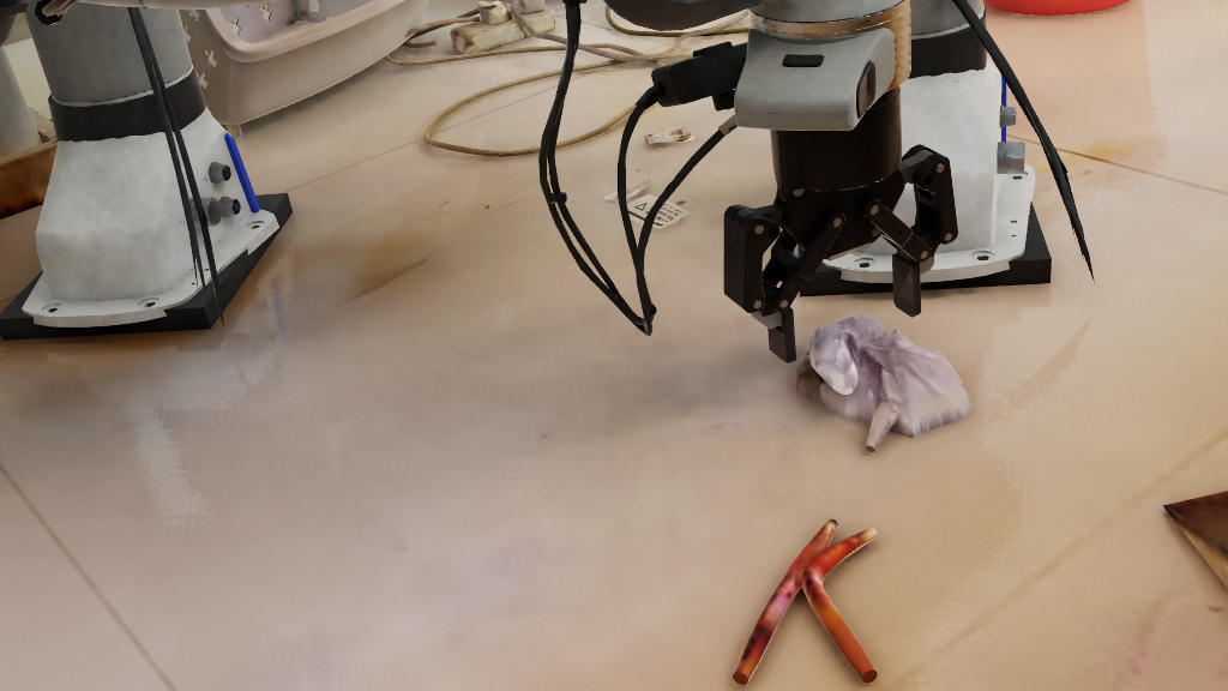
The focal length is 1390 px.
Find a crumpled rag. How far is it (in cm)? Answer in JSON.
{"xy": [886, 368], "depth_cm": 83.9}
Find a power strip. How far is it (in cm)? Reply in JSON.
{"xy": [471, 31], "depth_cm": 153.4}
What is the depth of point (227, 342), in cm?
102.1
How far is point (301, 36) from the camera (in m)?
1.328
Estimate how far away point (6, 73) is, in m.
1.275
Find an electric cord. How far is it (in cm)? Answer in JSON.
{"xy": [503, 85], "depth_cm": 142.1}
